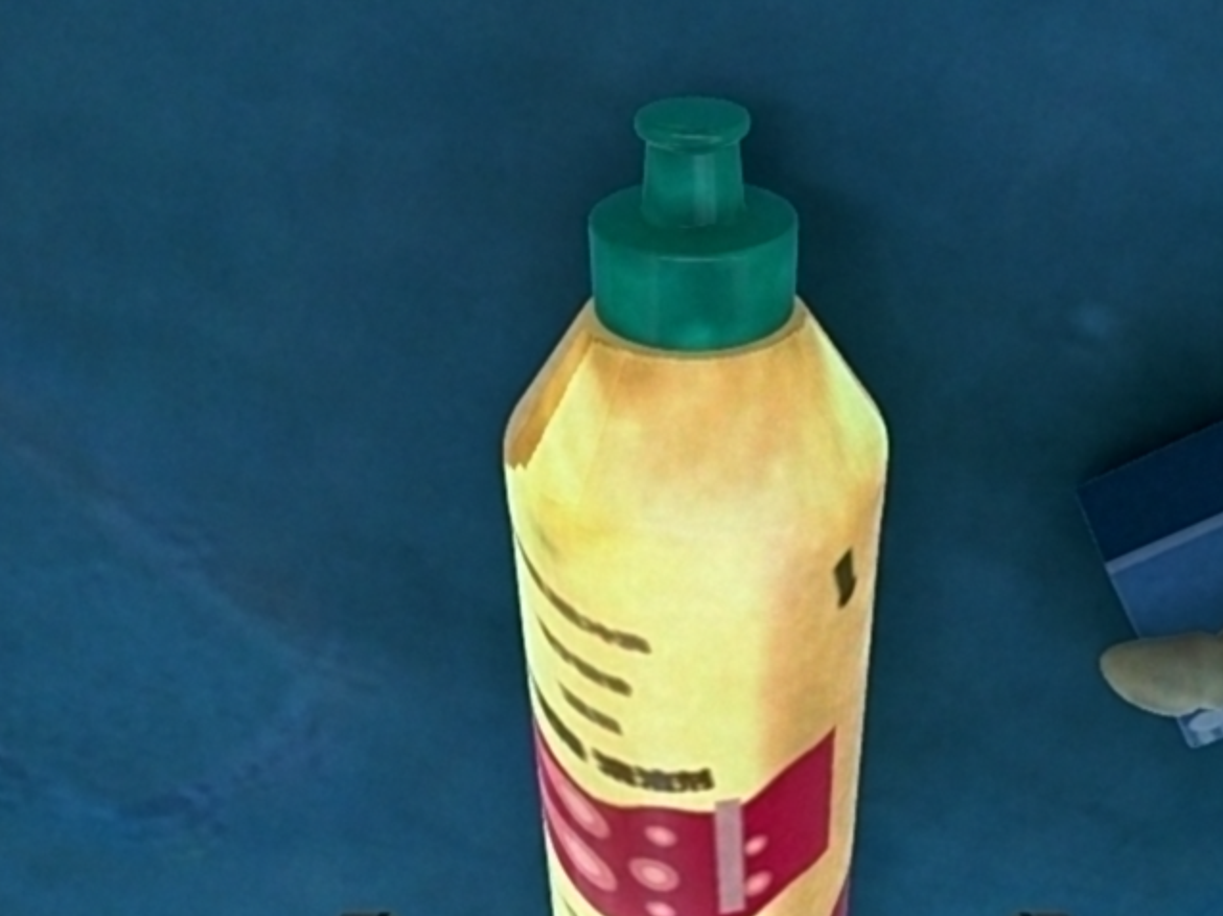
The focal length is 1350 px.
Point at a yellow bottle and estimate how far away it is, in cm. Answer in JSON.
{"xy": [752, 652], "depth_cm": 19.6}
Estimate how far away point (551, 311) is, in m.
0.226
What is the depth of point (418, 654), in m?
0.270
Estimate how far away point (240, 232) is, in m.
0.218
